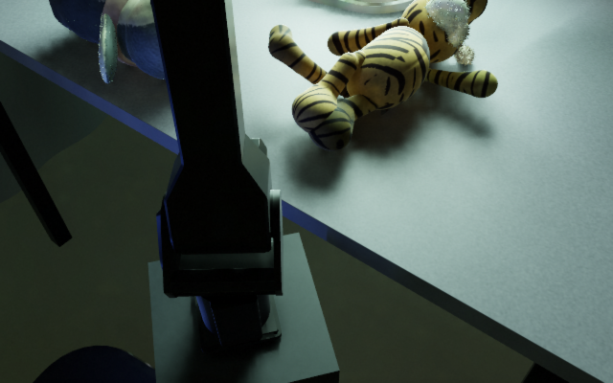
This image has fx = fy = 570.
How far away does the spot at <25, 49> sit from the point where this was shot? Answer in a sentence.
The camera sees the spot at <25, 49> at a depth of 73.9 centimetres.
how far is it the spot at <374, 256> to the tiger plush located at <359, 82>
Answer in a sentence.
The spot at <374, 256> and the tiger plush located at <359, 82> sit about 19.1 centimetres from each other.
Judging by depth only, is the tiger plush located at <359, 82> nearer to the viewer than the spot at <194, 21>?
no
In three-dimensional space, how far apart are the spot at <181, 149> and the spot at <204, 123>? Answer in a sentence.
The vector from the spot at <181, 149> to the spot at <204, 123> has a length of 2.6 centimetres.
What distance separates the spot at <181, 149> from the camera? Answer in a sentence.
The camera's distance to the spot at <181, 149> comes out to 35.6 centimetres.
